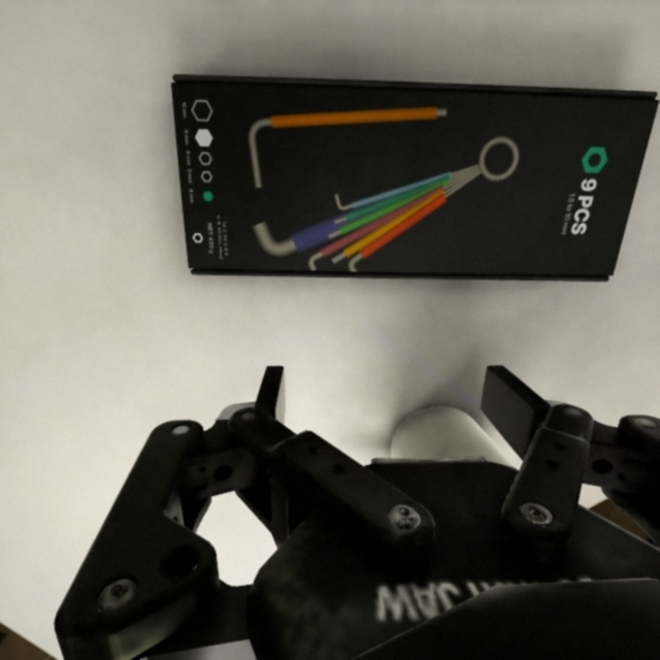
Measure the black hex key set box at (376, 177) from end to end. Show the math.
Real size ≈ 24.3 cm
Endpoints: (179, 174), (637, 183)
Apparent size = √((637 − 179)² + (183 − 174)²) = 458 px
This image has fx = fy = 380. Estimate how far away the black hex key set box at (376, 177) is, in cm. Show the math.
Distance from the camera = focal length × real size ÷ apparent size = 380 × 24.3 ÷ 458 = 20.2 cm
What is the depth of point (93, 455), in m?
0.284
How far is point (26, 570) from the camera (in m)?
0.317
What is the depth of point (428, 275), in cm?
21.5
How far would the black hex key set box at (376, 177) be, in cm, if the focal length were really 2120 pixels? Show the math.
Distance from the camera = focal length × real size ÷ apparent size = 2120 × 24.3 ÷ 458 = 112.5 cm
